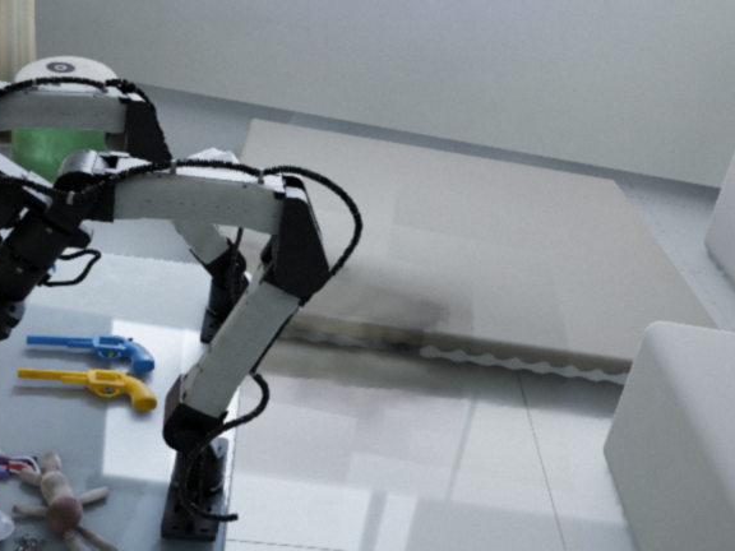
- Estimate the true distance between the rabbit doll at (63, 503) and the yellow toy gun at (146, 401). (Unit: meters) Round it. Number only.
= 0.3
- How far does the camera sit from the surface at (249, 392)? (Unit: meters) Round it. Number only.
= 2.2
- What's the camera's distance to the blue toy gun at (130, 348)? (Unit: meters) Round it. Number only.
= 1.5
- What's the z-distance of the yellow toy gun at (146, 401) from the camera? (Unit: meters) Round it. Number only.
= 1.4
